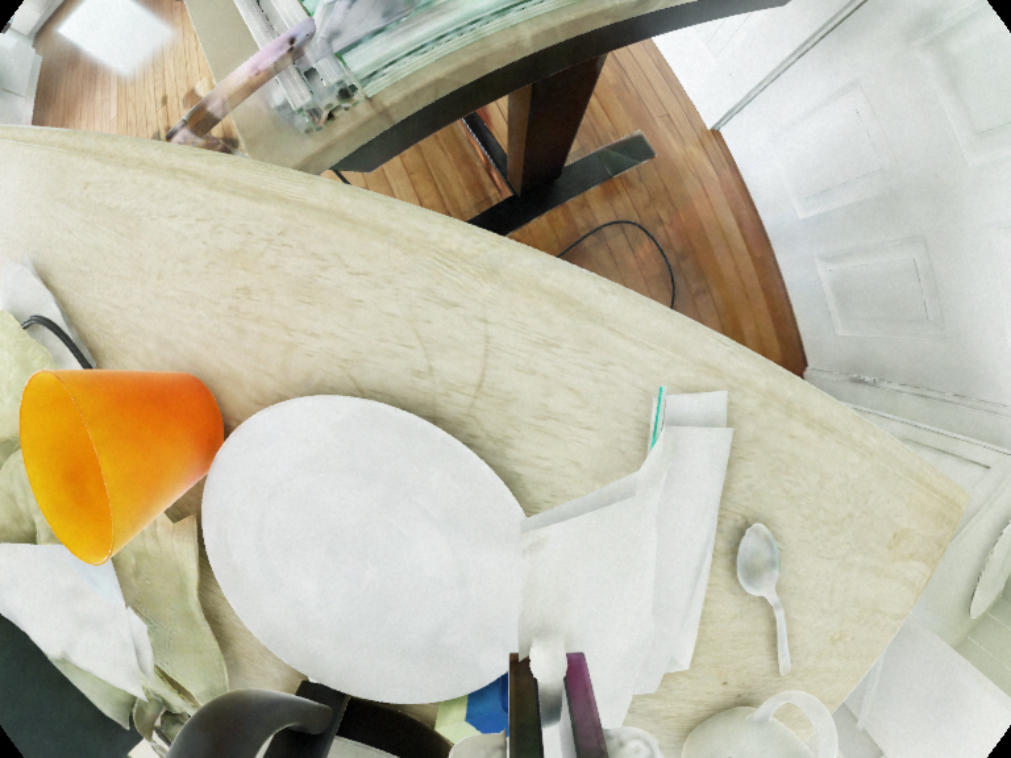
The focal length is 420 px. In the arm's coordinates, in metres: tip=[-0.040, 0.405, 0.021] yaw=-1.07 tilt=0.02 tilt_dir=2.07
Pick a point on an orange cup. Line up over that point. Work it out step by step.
Orange cup: pixel (91, 450)
Spot straight below the gripper: (534, 552)
Gap right in the picture ≈ -0.211 m
Gap up in the picture ≈ 0.039 m
Picture right, in the arm's axes = (cos(yaw), sin(yaw)) = (cos(-1.07), sin(-1.07)) = (0.480, -0.877)
Picture up, in the arm's axes = (-sin(yaw), cos(yaw)) = (0.877, 0.480)
Move = gap right * picture right + gap up * picture up = -0.211 * (0.480, -0.877) + 0.039 * (0.877, 0.480) = (-0.067, 0.204) m
New position = tip + move = (-0.040, 0.405) + (-0.067, 0.204) = (-0.107, 0.609) m
Distance to move = sqrt((-0.067)^2 + 0.204^2) = 0.215 m
Lined up before moving (within 0.02 m)? 0.215 >= 0.02, so no
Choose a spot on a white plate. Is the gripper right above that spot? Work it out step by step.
White plate: pixel (341, 495)
Spot straight below the gripper: (534, 552)
Gap right in the picture ≈ -0.086 m
Gap up in the picture ≈ 0.016 m
Picture right, in the arm's axes = (cos(yaw), sin(yaw)) = (cos(-1.07), sin(-1.07)) = (0.480, -0.877)
Picture up, in the arm's axes = (-sin(yaw), cos(yaw)) = (0.877, 0.480)
Move = gap right * picture right + gap up * picture up = -0.086 * (0.480, -0.877) + 0.016 * (0.877, 0.480) = (-0.027, 0.083) m
New position = tip + move = (-0.040, 0.405) + (-0.027, 0.083) = (-0.067, 0.488) m
Distance to move = sqrt((-0.027)^2 + 0.083^2) = 0.087 m
Lined up (within 0.02 m)? 0.087 >= 0.02, so no
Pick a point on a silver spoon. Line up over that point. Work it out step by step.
Silver spoon: pixel (756, 578)
Spot straight below the gripper: (534, 552)
Gap right in the picture ≈ 0.120 m
Gap up in the picture ≈ -0.036 m
Picture right, in the arm's axes = (cos(yaw), sin(yaw)) = (cos(-1.07), sin(-1.07)) = (0.480, -0.877)
Picture up, in the arm's axes = (-sin(yaw), cos(yaw)) = (0.877, 0.480)
Move = gap right * picture right + gap up * picture up = 0.120 * (0.480, -0.877) + (-0.036) * (0.877, 0.480) = (0.026, -0.123) m
New position = tip + move = (-0.040, 0.405) + (0.026, -0.123) = (-0.014, 0.282) m
Distance to move = sqrt(0.026^2 + (-0.123)^2) = 0.126 m
Lined up before moving (within 0.02 m)? 0.126 >= 0.02, so no
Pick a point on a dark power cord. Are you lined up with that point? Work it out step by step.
Dark power cord: pixel (63, 336)
Spot straight below the gripper: (534, 552)
Gap right in the picture ≈ -0.276 m
Gap up in the picture ≈ 0.096 m
Picture right, in the arm's axes = (cos(yaw), sin(yaw)) = (cos(-1.07), sin(-1.07)) = (0.480, -0.877)
Picture up, in the arm's axes = (-sin(yaw), cos(yaw)) = (0.877, 0.480)
Move = gap right * picture right + gap up * picture up = -0.276 * (0.480, -0.877) + 0.096 * (0.877, 0.480) = (-0.048, 0.288) m
New position = tip + move = (-0.040, 0.405) + (-0.048, 0.288) = (-0.088, 0.693) m
Distance to move = sqrt((-0.048)^2 + 0.288^2) = 0.292 m
Lined up (within 0.02 m)? 0.292 >= 0.02, so no
